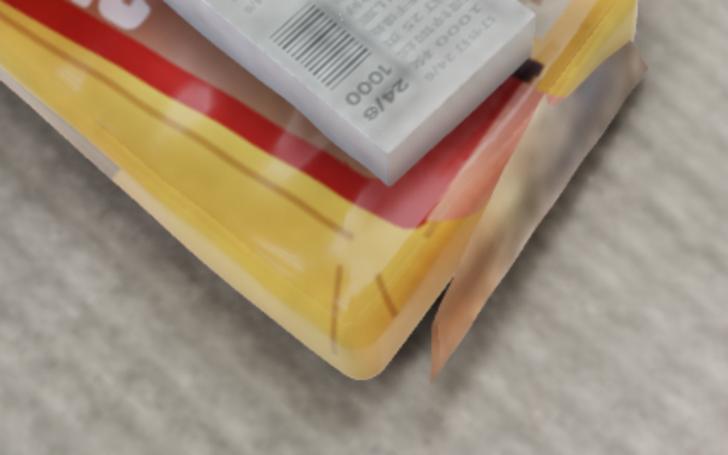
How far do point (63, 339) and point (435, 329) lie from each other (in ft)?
0.20

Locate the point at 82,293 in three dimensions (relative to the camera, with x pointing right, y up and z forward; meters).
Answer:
(-0.043, -0.010, 0.325)

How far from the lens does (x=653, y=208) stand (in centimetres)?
32.1

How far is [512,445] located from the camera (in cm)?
30.9

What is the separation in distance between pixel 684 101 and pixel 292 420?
0.08 m

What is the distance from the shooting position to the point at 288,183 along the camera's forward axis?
0.996 feet

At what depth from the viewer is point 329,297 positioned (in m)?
0.29

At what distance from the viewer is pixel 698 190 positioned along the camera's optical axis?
0.32 metres

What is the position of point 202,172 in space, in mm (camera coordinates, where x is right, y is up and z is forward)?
(-24, 8, 304)

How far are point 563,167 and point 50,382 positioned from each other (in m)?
0.09

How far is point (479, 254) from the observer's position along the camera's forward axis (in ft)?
0.98

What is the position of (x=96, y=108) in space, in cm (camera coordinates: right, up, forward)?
(-4.0, 1.8, 31.1)

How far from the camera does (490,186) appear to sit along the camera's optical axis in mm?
305

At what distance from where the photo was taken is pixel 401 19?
298mm

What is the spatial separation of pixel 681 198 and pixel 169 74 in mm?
81

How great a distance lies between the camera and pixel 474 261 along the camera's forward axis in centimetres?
29.8
